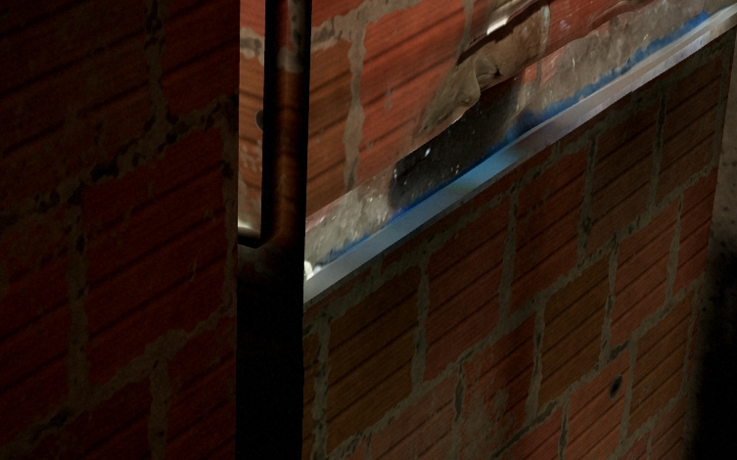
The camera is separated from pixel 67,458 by 6 ft.
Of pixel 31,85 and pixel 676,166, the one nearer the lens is pixel 31,85.
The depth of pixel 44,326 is 5 ft.
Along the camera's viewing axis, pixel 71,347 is 5 ft out.
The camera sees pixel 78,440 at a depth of 6 ft.
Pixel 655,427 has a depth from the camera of 10 ft.
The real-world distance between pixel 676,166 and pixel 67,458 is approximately 5 ft.
